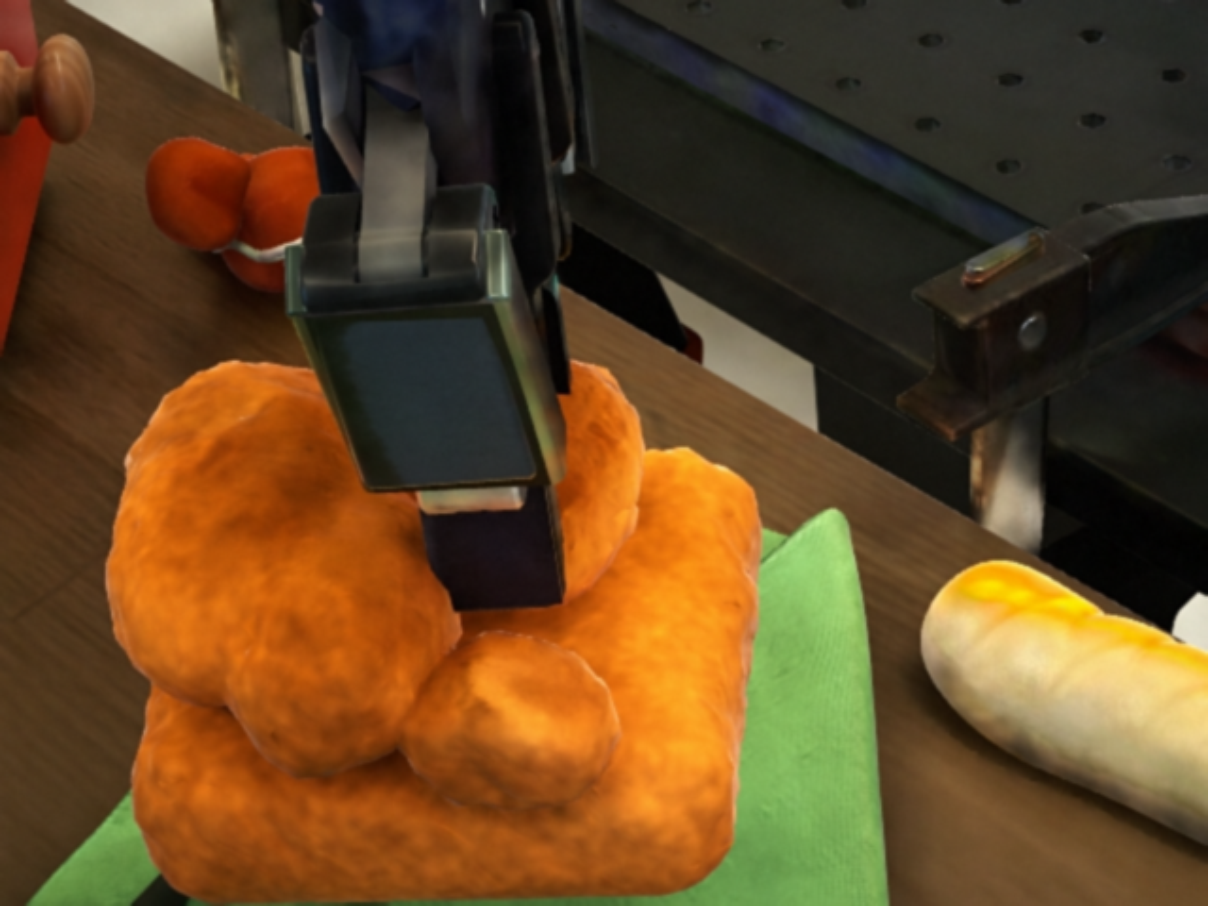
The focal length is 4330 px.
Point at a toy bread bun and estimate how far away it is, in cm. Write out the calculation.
Pixel: (1131, 706)
Edge pixels: (1046, 771), (1119, 617)
Size in pixels = sqrt((1119 - 1046)^2 + (771 - 617)^2) = 170 px
Real size ≈ 3.1 cm
Depth = focal length * real size / size in pixels = 4330 * 3.1 / 170 = 79.0 cm
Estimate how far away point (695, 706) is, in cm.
70.5
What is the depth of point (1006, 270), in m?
0.831
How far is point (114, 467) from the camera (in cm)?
89.8
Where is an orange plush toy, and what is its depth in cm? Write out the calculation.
Pixel: (510, 748)
Edge pixels: (113, 632), (756, 632)
Size in pixels = 756 - 113 = 643 px
Real size ≈ 10.9 cm
Depth = focal length * real size / size in pixels = 4330 * 10.9 / 643 = 73.4 cm
